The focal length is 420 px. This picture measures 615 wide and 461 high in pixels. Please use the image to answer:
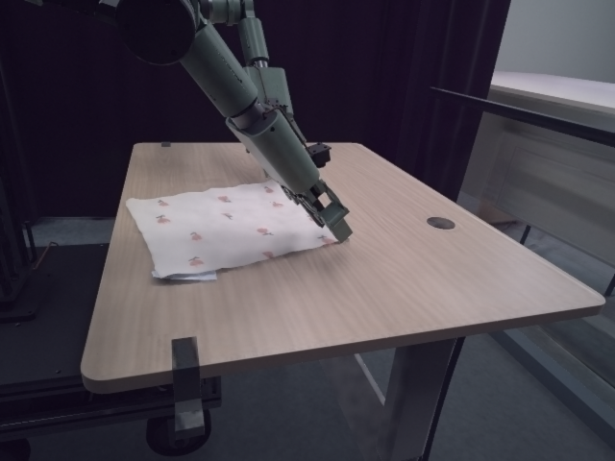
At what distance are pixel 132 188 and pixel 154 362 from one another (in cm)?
46.0

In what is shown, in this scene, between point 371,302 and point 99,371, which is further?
point 371,302

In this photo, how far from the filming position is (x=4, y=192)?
2.911 ft

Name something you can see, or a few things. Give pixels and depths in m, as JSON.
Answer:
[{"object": "white cloth", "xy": [250, 224], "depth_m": 0.646}]

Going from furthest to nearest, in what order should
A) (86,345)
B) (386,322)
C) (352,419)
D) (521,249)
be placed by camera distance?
(352,419) > (521,249) > (386,322) > (86,345)

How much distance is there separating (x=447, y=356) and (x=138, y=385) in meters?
0.360

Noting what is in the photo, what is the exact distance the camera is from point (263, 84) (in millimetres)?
787

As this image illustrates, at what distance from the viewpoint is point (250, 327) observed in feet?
1.405

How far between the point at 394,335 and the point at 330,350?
0.231ft

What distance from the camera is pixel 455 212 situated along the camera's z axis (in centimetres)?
76.2

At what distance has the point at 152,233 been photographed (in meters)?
0.590

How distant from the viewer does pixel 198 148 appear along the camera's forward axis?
3.377ft

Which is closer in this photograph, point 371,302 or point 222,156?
point 371,302

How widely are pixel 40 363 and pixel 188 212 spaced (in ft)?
1.392

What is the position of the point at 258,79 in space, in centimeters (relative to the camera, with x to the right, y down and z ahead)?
(-9.3, -28.5, 79.2)

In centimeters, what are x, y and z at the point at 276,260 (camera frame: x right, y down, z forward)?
(-4.1, 4.0, 55.5)

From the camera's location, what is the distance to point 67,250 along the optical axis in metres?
1.159

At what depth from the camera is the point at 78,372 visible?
76.6 cm
